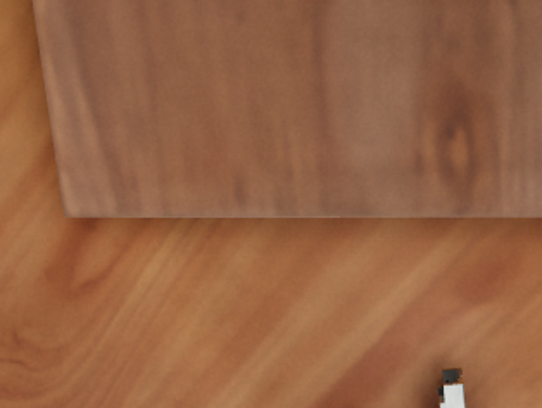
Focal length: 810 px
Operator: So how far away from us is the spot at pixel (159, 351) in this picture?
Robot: 271 millimetres
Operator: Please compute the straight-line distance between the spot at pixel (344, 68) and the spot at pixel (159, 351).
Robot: 111 millimetres
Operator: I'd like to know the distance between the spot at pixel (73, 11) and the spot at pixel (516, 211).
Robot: 133 millimetres
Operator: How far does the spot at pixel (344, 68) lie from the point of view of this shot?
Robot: 227 millimetres
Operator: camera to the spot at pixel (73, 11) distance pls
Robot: 236 millimetres
